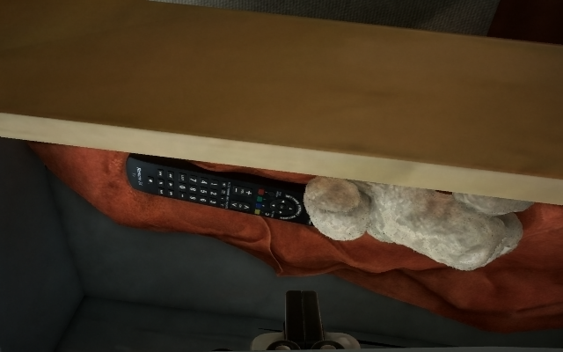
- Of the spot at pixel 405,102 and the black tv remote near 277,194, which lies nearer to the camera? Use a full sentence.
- Checking the spot at pixel 405,102 against the black tv remote near 277,194, the one with less depth is the spot at pixel 405,102.
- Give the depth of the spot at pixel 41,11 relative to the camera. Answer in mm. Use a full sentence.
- Measured from the camera, the spot at pixel 41,11 is 387 mm away.
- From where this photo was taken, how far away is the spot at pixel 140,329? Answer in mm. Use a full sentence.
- Seen from the camera, the spot at pixel 140,329 lies at a depth of 631 mm.
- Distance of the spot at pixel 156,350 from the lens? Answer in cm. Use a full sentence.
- In camera coordinates, the spot at pixel 156,350 has a depth of 61 cm.
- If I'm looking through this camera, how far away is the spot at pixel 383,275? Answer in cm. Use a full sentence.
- In camera coordinates, the spot at pixel 383,275 has a depth of 56 cm.
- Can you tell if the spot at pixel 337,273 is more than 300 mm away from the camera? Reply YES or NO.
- YES.
